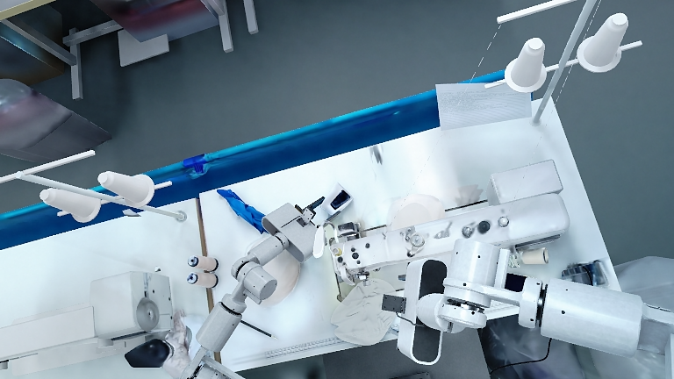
Which sits in front relative to the camera, the surface at (119, 103) or the thread stand pole located at (41, 181)? -> thread stand pole located at (41, 181)
Pick the farther one: the surface at (279, 186) or the white sewing machine located at (477, 221). -> surface at (279, 186)
Estimate the camera's range to the surface at (466, 24). (Unit: centimeters) Just the number. -> 225
Estimate the distance that separates the white sewing machine located at (477, 221) and the thread stand pole located at (41, 181). (Unit: centimeters) Just the number. -> 93
In this picture, how far from the camera is the surface at (36, 316) (centimeters)? Just the number. -> 153
Give the 3D distance separating the surface at (36, 316) and the surface at (279, 186). (Unit: centimeters) Just the number. -> 90
As seen in the photo, which lies farther from the camera: the surface at (537, 185) or the surface at (254, 222)? -> surface at (254, 222)
